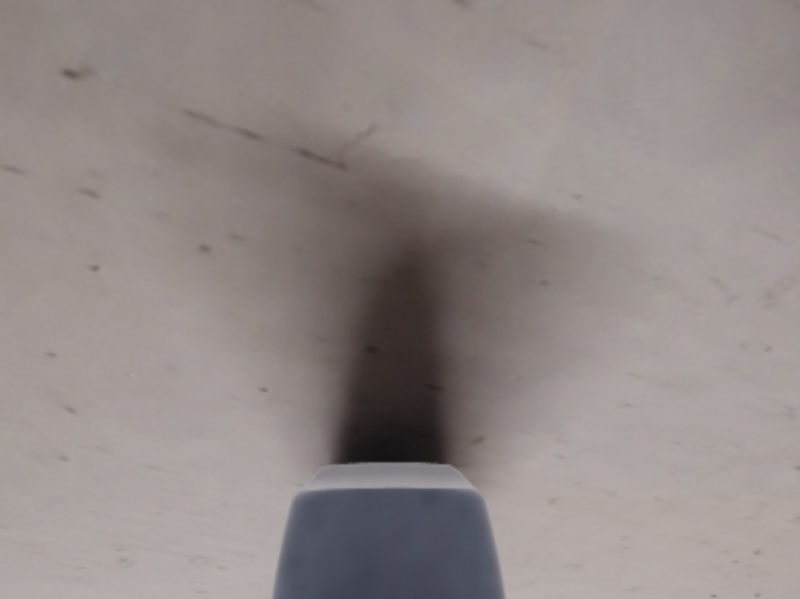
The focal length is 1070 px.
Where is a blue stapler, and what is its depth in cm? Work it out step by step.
Location: (372, 575)
Edges: (271, 590), (504, 590)
Apparent span = 504 - 271 = 233 px
Physical span ≈ 2.5 cm
Depth = focal length * physical span / apparent span = 1070 * 2.5 / 233 = 11.5 cm
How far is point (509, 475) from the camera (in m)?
0.166
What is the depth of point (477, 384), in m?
0.143
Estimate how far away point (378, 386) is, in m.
0.143
